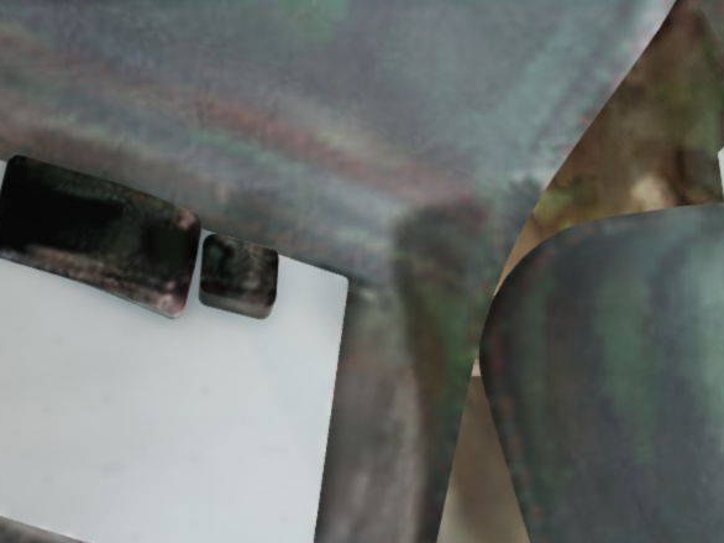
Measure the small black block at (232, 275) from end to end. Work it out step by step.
True span ≈ 4.6 cm
Opposite edges: (200, 267), (276, 286)
Span in the image = √((276 − 200)² + (286 − 267)²) = 78 px
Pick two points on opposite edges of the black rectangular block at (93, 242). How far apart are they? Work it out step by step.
True span ≈ 6.5 cm
Opposite edges: (79, 283), (115, 182)
Span in the image = √((115 − 79)² + (283 − 182)²) = 107 px
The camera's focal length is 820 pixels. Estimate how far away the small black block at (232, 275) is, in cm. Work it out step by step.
Distance from the camera = focal length × true span / span in the image = 820 × 4.6 / 78 = 48.4 cm
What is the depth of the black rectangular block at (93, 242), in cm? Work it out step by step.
Distance from the camera = focal length × true span / span in the image = 820 × 6.5 / 107 = 49.8 cm
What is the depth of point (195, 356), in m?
0.49
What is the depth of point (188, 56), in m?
0.50
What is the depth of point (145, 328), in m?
0.49
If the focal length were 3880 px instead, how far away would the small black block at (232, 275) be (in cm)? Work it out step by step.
Distance from the camera = focal length × true span / span in the image = 3880 × 4.6 / 78 = 228.8 cm
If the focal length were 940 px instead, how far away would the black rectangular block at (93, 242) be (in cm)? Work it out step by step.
Distance from the camera = focal length × true span / span in the image = 940 × 6.5 / 107 = 57.1 cm
